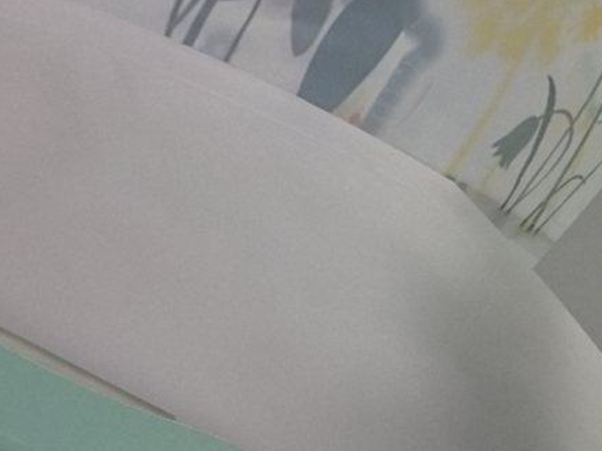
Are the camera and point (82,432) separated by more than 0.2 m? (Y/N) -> N
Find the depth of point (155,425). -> 0.096 m
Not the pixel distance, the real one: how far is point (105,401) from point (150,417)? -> 0.008 m
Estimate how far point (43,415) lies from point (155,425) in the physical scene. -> 0.021 m
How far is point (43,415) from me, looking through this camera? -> 0.083 m
